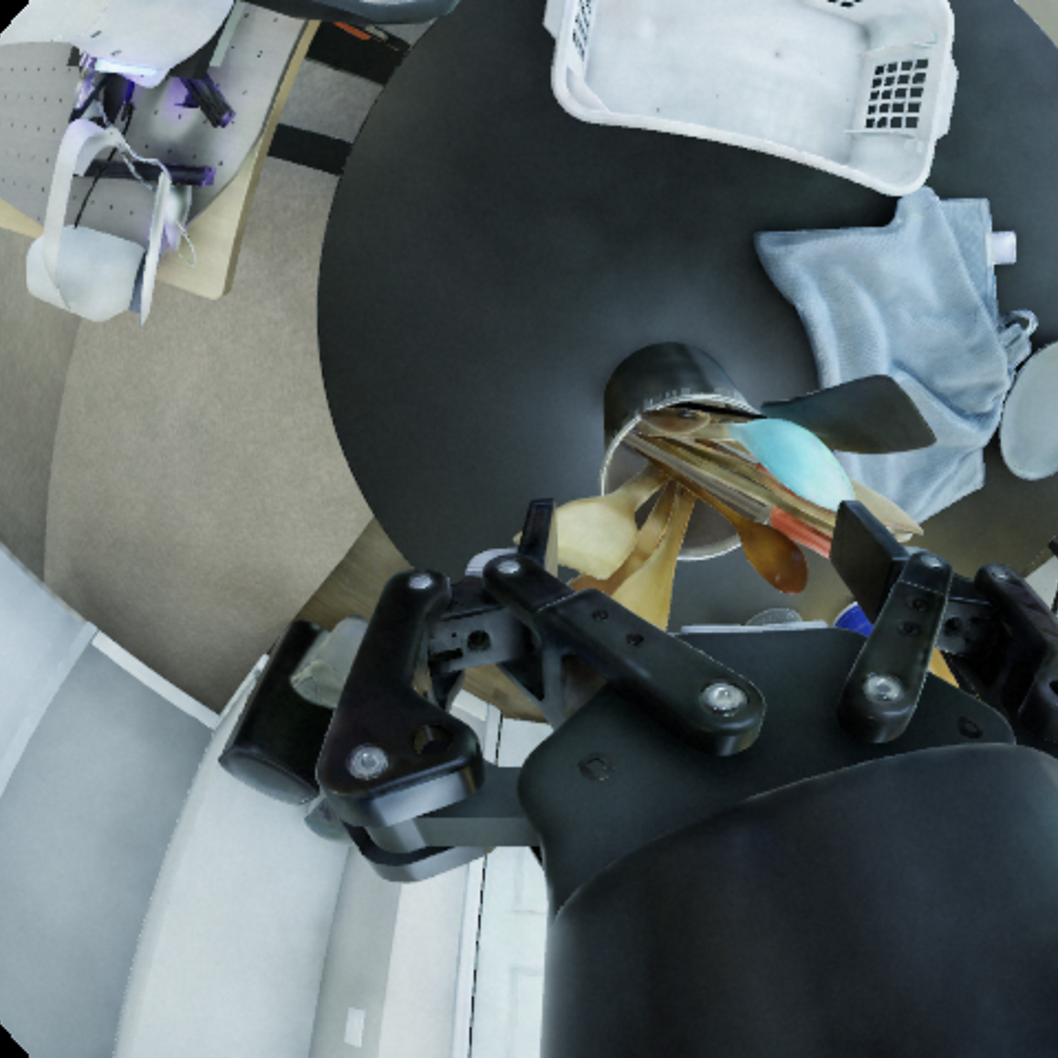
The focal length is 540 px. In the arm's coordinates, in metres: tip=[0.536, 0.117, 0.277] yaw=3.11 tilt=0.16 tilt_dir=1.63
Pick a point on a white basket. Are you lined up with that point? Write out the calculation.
White basket: at (735, 65)
Spot straight below the gripper: (624, 290)
Error right in the picture ≈ 0.093 m
Error up in the picture ≈ 0.220 m
Picture right, in the arm's axes = (cos(yaw), sin(yaw)) = (cos(3.11), sin(3.11)) = (-1.000, 0.032)
Picture up, in the arm's axes = (-sin(yaw), cos(yaw)) = (-0.032, -1.000)
Move = error right · picture right + error up · picture up = 0.093 · (-1.000, 0.032) + 0.220 · (-0.032, -1.000) = (-0.100, -0.217) m
New position = tip + move = (0.536, 0.117) + (-0.100, -0.217) = (0.436, -0.100) m
Length of the move = √((-0.100)² + (-0.217)²) = 0.239 m
Lined up (within 0.02 m)? 0.239 ≥ 0.02, so no
